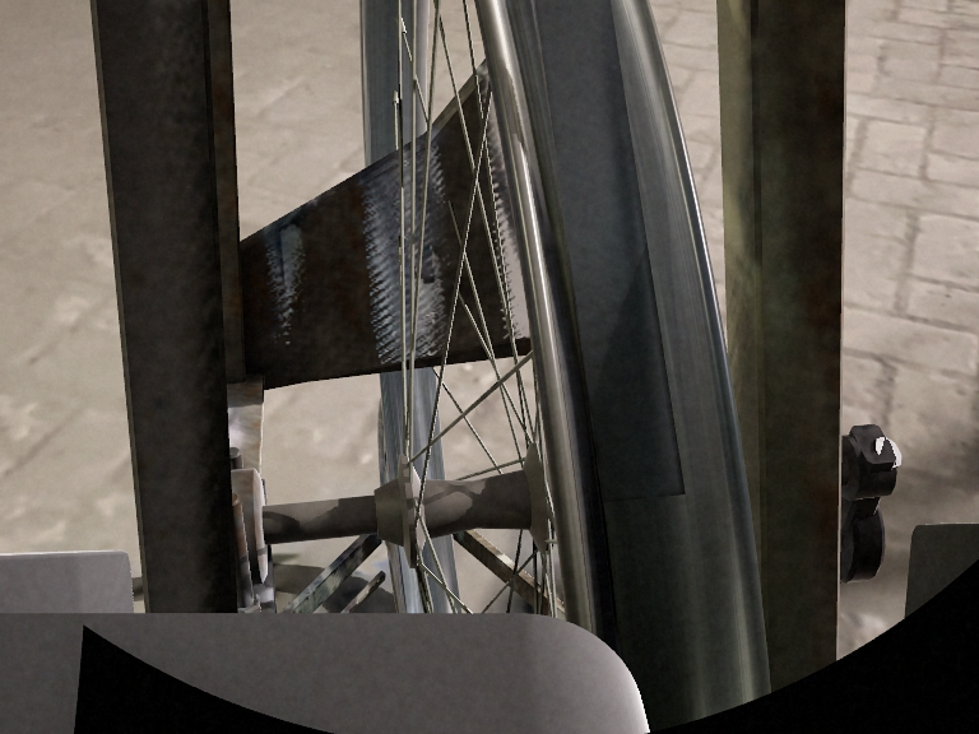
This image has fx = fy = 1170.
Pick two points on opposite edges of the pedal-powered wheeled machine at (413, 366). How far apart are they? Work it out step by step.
Real size ≈ 20.3 cm
Edges: (122, 366), (842, 366)
Size in pixels = 842 - 122 = 720 px
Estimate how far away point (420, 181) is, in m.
0.611
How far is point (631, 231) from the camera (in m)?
0.250
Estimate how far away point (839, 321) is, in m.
0.336
